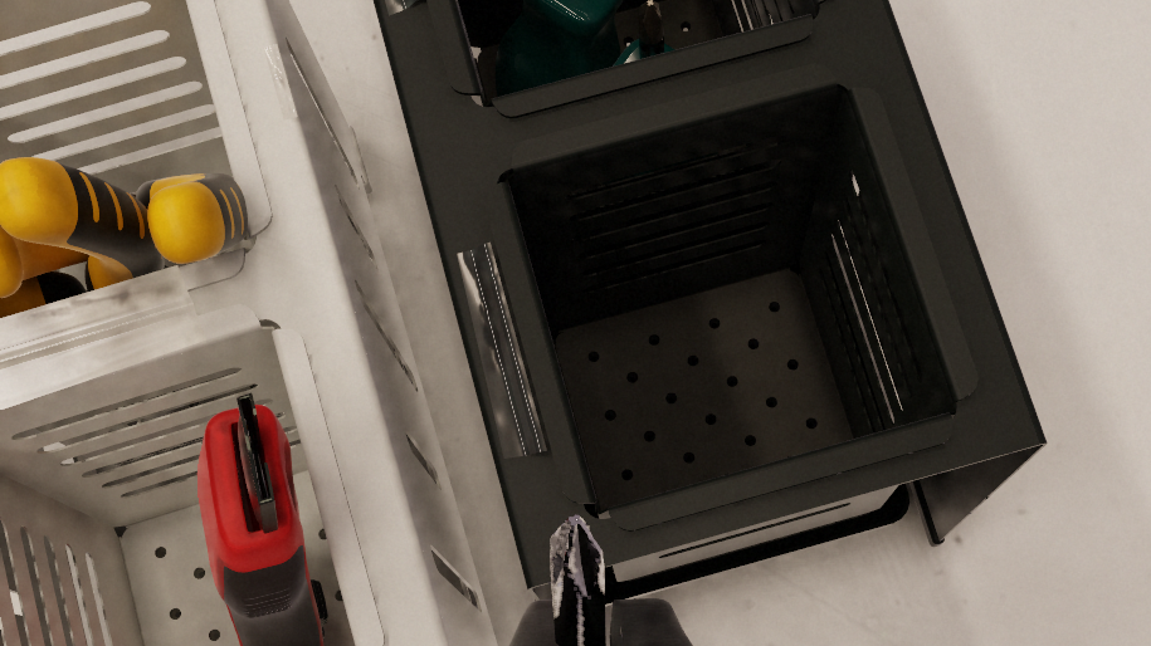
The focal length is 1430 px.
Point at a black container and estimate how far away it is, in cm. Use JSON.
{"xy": [677, 434], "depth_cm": 40.4}
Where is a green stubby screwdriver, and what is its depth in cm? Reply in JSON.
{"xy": [541, 39], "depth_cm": 37.9}
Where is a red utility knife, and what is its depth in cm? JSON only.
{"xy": [238, 504], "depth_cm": 25.3}
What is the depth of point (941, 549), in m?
0.413
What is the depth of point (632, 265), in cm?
37.6
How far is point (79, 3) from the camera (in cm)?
32.6
